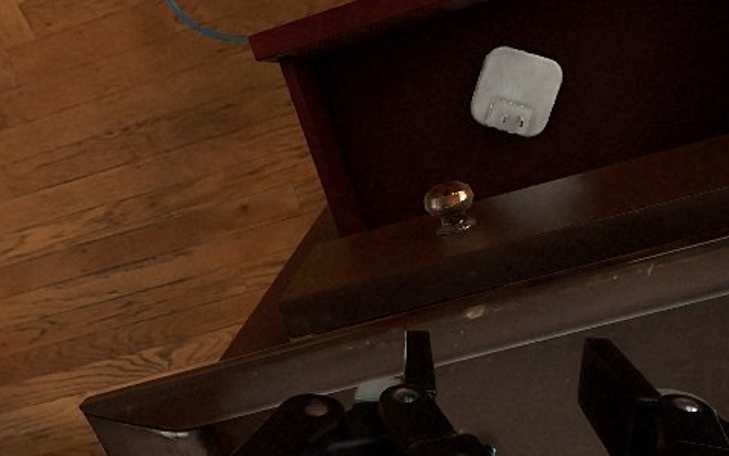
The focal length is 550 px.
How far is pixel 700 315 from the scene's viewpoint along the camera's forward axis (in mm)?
217

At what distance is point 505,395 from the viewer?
0.772ft

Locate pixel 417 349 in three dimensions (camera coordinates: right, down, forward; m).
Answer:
(0.014, 0.032, 0.146)

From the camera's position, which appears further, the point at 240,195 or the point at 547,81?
the point at 240,195

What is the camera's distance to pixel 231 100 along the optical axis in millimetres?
880

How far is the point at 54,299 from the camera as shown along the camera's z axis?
99.9 centimetres

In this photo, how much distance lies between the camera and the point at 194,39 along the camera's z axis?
86.1cm

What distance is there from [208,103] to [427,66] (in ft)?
1.760

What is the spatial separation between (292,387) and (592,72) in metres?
0.346

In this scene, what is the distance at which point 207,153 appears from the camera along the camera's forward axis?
2.971ft

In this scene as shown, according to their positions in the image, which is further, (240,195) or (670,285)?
(240,195)

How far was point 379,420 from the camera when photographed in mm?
117

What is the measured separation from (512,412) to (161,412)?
14.7cm

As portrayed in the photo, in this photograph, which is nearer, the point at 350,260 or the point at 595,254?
the point at 595,254

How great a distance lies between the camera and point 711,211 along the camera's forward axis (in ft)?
0.781

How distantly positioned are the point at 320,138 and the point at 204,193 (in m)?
0.578

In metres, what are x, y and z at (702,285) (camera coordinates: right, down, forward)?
(0.122, 0.021, 0.192)

